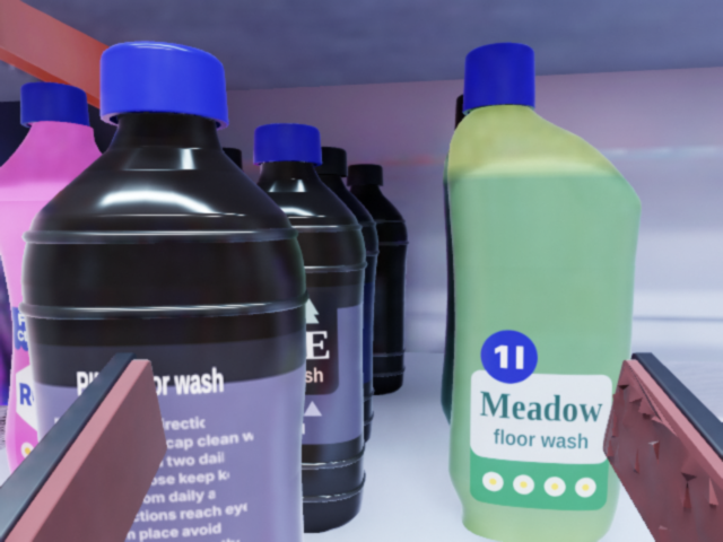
what depth is pixel (32, 435) at
Answer in cm. Leave out the unit.
27.5
Find the distance between pixel (486, 98) and the camera. Answer in cm. Leave out the unit.
22.7
How far off is pixel (114, 434) from whoever took this picture? Answer in cm. Leave out the unit.
8.1
